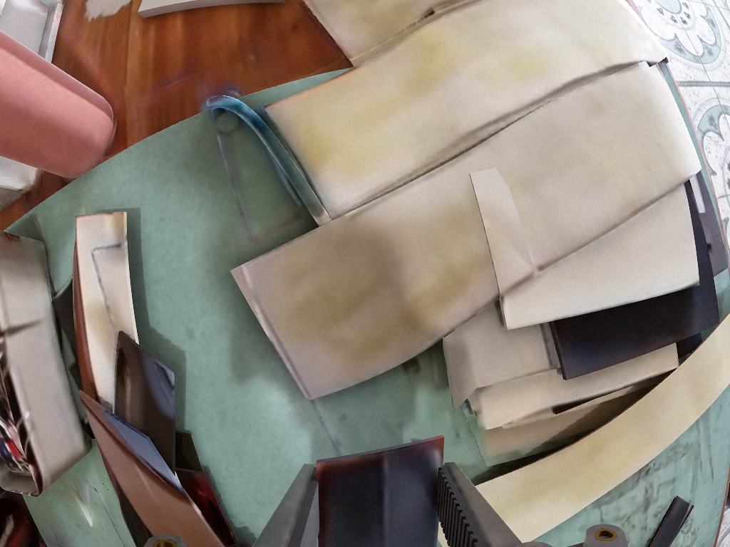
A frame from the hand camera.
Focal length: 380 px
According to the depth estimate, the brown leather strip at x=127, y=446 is 17 cm from the camera.
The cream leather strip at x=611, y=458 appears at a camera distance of 17 cm.
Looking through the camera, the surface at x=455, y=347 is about 17 cm away.
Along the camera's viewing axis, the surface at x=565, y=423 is 18 cm out.
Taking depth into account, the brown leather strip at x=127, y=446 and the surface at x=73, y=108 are 21 cm apart.
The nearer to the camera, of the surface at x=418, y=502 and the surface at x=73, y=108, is the surface at x=418, y=502.
